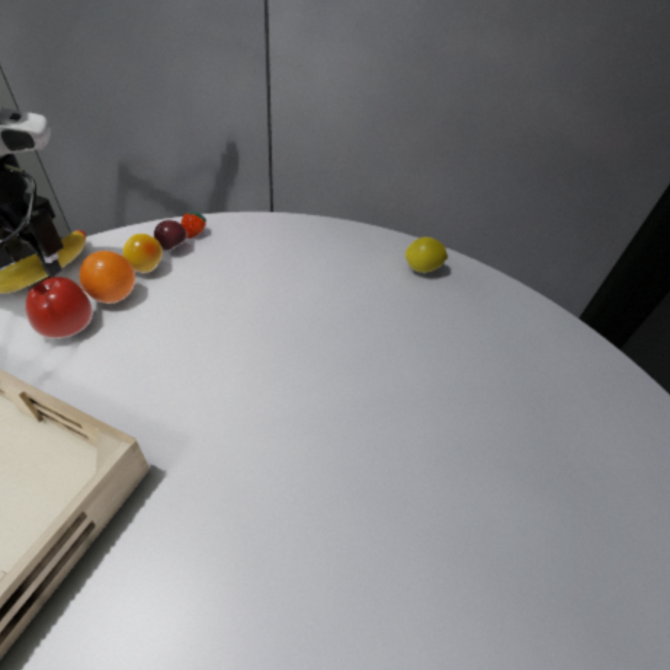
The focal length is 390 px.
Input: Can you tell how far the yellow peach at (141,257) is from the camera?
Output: Approx. 57.8 centimetres.
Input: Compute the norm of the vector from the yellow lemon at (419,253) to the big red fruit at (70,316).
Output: Approx. 48.4 centimetres.
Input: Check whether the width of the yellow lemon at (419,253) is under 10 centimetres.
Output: Yes.
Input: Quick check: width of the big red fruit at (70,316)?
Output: Approx. 7.6 centimetres.
